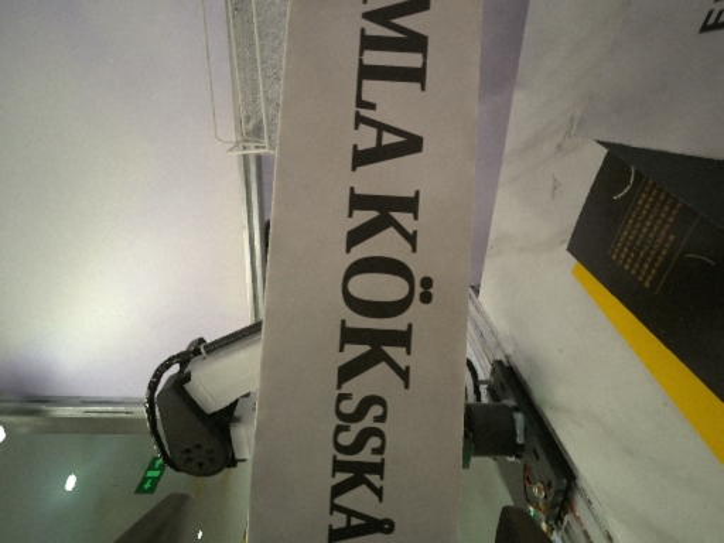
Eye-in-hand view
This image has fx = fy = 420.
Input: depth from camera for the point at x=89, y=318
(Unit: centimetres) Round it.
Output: ~78 centimetres
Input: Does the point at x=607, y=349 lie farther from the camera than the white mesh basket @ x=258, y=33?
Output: nope
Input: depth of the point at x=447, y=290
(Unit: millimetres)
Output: ~71 millimetres
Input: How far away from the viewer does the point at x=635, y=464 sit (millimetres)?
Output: ~327 millimetres
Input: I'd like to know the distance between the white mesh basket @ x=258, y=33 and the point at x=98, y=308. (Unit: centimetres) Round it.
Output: ~59 centimetres
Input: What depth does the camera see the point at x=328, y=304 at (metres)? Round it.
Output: ~0.07 metres
